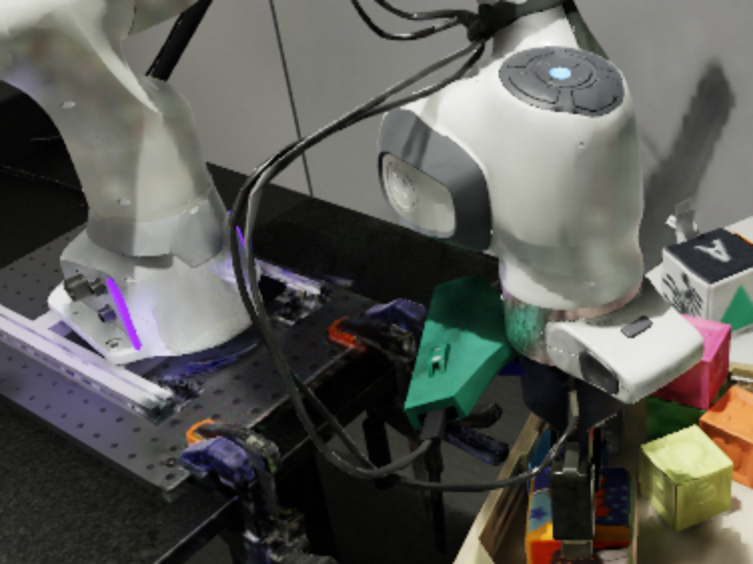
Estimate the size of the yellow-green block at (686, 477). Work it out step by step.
Real size ≈ 7.3 cm
Edges: (669, 434), (703, 519)
Size in the image = √((703 − 669)² + (519 − 434)²) = 92 px
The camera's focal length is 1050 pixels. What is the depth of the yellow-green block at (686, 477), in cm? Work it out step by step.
Distance = focal length × real size / size in the image = 1050 × 7.3 / 92 = 83.3 cm
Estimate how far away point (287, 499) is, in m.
1.079
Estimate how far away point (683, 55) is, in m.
1.629
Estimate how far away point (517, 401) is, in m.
2.130
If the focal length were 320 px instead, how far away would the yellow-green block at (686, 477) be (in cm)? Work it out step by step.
Distance = focal length × real size / size in the image = 320 × 7.3 / 92 = 25.4 cm
